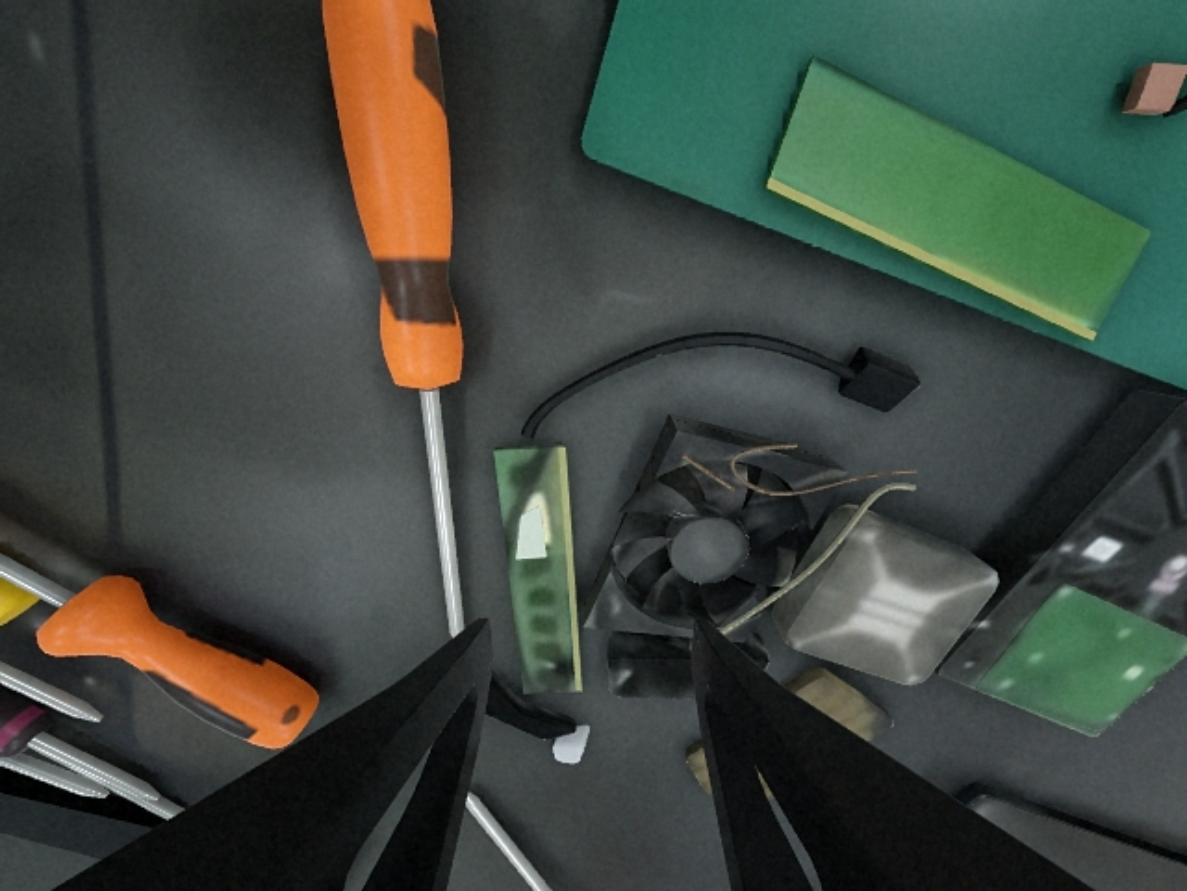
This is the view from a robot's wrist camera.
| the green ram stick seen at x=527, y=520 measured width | 3.1 cm |
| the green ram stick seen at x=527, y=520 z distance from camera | 20.3 cm |
